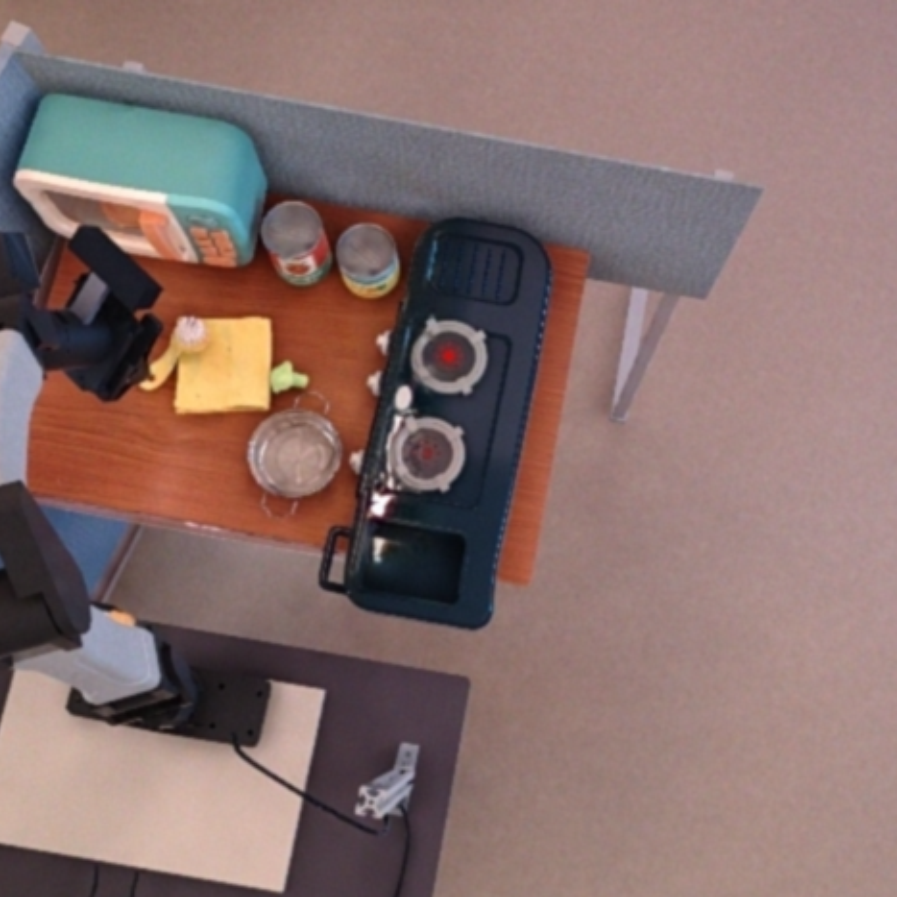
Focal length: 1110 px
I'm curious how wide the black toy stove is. Approximately 0.16 m.
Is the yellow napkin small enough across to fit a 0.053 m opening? No.
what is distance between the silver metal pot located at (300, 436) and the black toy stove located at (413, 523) Approximately 0.17 m.
